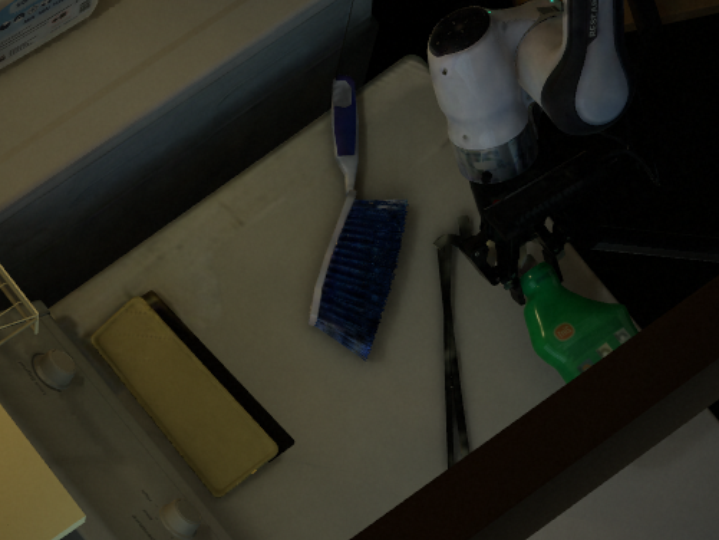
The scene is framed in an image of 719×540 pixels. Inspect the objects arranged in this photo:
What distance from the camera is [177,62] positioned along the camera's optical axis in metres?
4.293

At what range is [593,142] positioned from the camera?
5423 mm

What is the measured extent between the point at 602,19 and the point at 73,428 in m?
0.701

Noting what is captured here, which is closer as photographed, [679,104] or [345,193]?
[345,193]

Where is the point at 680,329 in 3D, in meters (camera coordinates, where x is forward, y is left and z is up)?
(2.569, -0.211, -0.039)

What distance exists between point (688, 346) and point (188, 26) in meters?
1.822

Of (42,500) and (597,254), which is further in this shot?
(597,254)

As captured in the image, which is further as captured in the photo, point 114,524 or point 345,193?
point 345,193

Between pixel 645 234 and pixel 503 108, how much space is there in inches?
8.54

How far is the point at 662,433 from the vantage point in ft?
8.734

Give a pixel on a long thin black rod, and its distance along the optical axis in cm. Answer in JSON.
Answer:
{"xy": [449, 371], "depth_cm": 428.0}

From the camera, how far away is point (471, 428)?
427.0 centimetres

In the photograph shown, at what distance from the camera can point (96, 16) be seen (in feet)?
14.127

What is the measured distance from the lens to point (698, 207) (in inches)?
212.76

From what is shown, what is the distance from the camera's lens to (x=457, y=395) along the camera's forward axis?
4275 mm

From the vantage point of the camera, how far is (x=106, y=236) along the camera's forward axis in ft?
14.907

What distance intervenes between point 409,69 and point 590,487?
70.98 inches

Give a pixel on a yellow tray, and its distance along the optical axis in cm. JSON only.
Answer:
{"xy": [158, 371], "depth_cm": 425.2}

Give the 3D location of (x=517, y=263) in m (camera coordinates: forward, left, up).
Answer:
(4.231, -0.171, 0.007)
